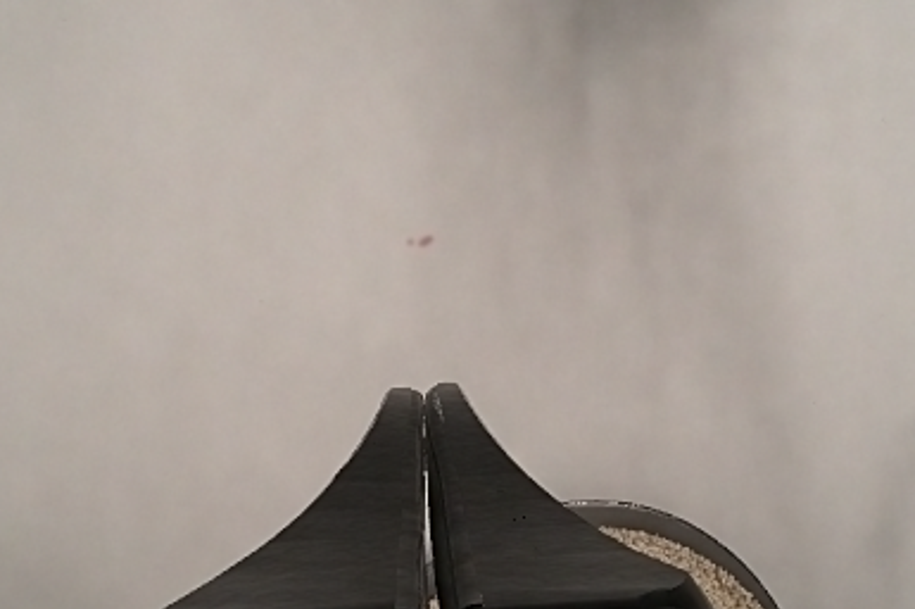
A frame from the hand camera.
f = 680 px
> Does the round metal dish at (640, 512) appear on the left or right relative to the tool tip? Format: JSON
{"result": "right"}
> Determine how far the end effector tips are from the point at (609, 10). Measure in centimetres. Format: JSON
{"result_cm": 29.1}
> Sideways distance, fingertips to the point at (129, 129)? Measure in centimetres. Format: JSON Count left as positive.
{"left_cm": 10.5}
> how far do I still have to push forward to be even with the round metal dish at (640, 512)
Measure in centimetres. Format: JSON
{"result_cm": 10.2}
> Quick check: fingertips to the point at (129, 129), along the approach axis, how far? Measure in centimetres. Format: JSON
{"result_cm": 16.0}
